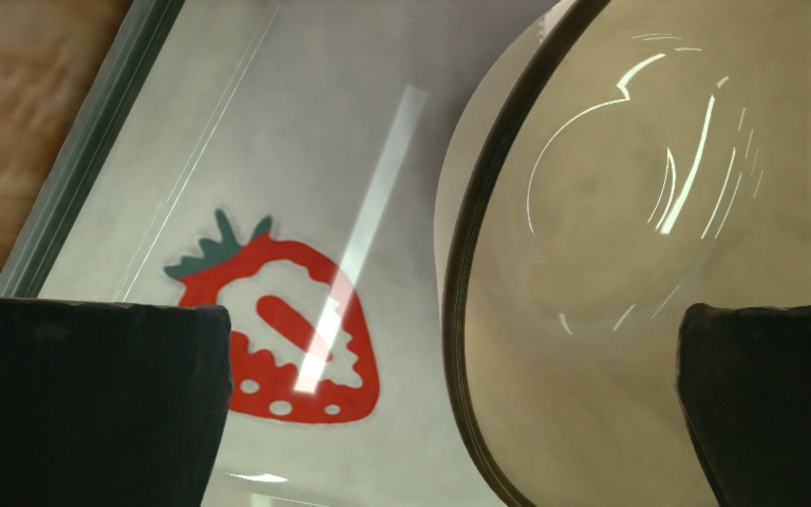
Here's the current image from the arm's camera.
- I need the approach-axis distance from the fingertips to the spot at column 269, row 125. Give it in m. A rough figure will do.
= 0.06
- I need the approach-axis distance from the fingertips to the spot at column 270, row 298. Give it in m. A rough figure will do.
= 0.05
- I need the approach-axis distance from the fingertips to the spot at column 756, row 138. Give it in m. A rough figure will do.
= 0.09
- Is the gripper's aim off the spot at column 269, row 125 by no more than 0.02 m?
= no
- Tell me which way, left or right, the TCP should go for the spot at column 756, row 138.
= right
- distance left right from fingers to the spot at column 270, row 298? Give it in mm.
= left: 39
